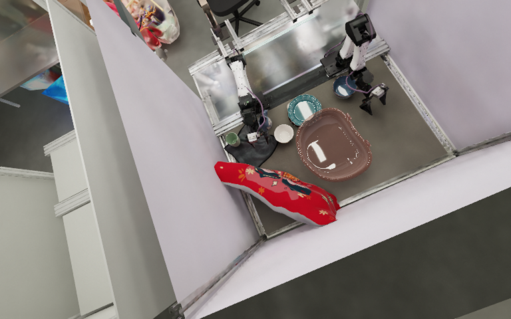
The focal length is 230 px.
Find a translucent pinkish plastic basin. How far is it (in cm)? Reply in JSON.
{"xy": [319, 134], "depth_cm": 139.6}
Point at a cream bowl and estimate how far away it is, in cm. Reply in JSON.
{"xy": [280, 135], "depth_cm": 144.4}
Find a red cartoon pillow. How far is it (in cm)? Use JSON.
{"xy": [303, 200], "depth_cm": 106.9}
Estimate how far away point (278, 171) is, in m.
1.375
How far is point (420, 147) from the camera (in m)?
1.274
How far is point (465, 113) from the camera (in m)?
1.114
